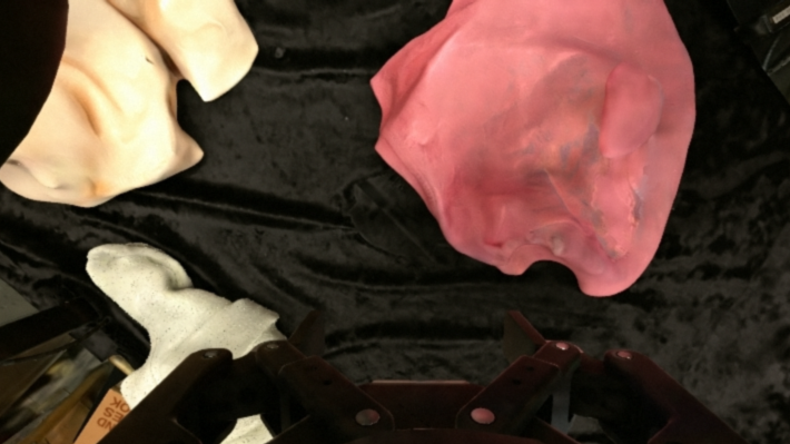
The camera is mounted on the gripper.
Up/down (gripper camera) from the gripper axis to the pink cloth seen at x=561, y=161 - up
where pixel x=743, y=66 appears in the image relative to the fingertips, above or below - above
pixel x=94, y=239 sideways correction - left: 286 millimeters
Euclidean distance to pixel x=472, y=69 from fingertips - 179 millimeters
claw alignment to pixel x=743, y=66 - right: 267 millimeters / up: 165 millimeters
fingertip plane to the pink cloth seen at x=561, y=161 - 105 millimeters
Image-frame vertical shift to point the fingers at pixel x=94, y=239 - up
